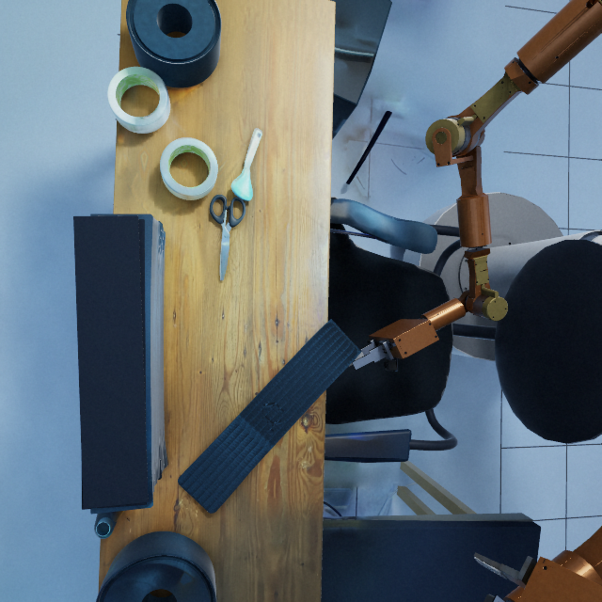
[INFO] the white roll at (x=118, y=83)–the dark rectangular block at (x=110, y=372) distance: 516 millimetres
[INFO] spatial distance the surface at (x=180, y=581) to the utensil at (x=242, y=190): 704 millimetres
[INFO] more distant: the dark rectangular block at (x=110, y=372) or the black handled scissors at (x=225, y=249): The black handled scissors
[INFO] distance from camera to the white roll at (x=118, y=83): 858 millimetres
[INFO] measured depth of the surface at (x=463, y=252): 1508 millimetres
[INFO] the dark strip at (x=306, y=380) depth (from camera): 955 millimetres
